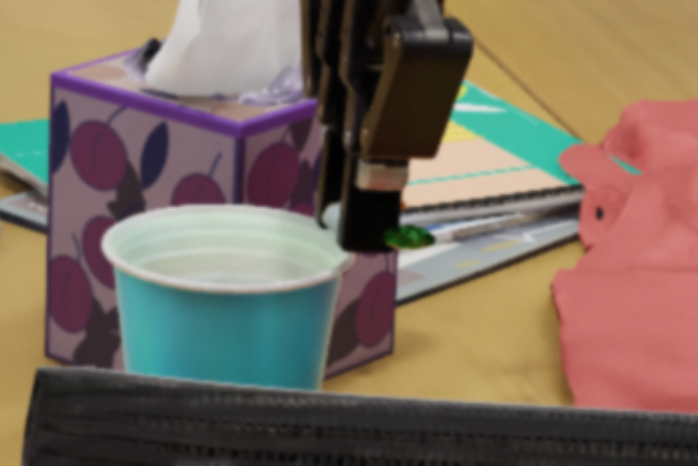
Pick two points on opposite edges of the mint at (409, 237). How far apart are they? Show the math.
Real span ≈ 1.8 cm
Opposite edges: (384, 237), (434, 237)
Apparent span = 434 - 384 = 50 px
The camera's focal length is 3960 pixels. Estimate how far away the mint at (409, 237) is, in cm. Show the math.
Depth = focal length * real span / apparent span = 3960 * 1.8 / 50 = 142.6 cm
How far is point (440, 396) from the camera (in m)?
1.696
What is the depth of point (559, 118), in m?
2.098
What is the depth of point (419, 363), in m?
1.733
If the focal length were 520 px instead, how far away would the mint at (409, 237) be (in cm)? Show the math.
Depth = focal length * real span / apparent span = 520 * 1.8 / 50 = 18.7 cm
